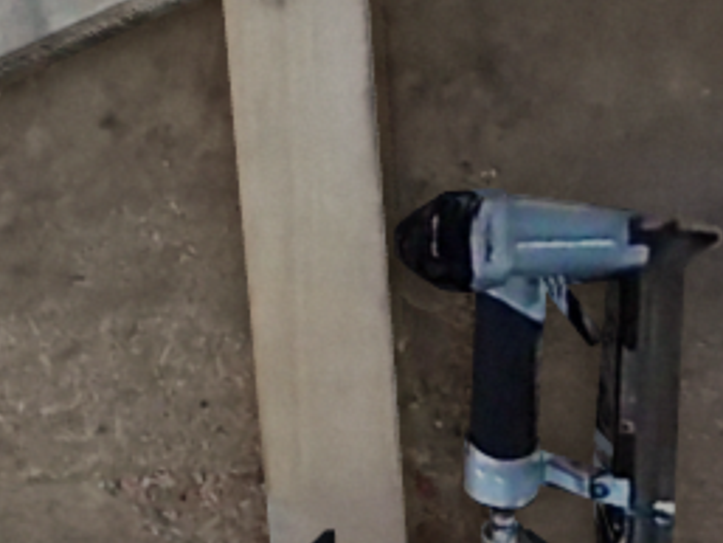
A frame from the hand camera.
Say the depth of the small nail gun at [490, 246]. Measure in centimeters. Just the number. 20.4
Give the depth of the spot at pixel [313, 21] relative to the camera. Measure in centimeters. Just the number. 25.0
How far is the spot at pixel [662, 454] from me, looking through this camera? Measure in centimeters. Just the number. 20.8
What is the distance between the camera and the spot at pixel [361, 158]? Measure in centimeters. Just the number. 24.6
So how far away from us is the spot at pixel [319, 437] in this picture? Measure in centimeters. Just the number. 24.9
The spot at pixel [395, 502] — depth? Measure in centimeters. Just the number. 24.3
